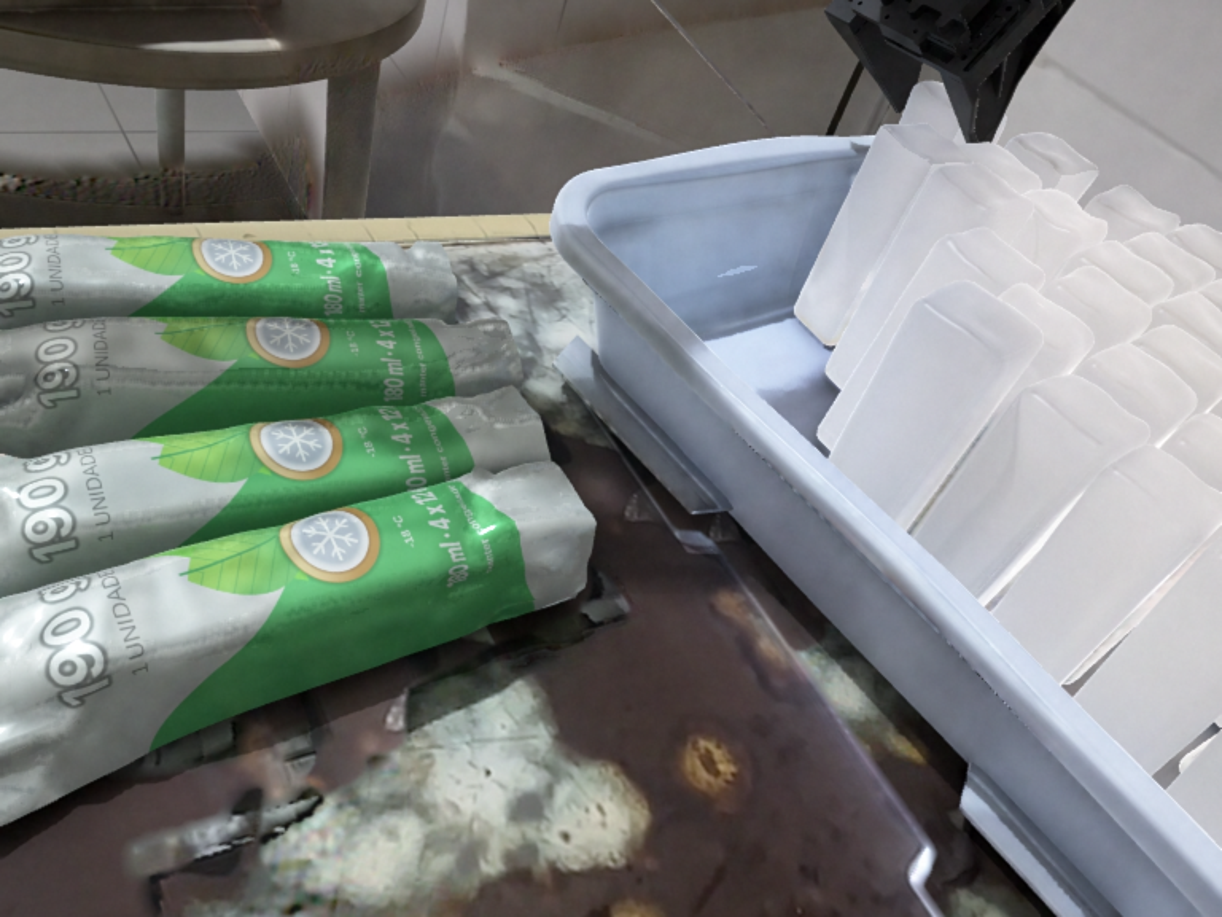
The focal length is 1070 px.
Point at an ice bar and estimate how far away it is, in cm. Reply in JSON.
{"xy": [1154, 502], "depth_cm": 37.3}
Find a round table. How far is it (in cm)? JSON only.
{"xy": [161, 56], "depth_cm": 105.6}
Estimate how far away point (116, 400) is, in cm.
38.6
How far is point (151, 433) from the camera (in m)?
0.398
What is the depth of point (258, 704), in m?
0.346
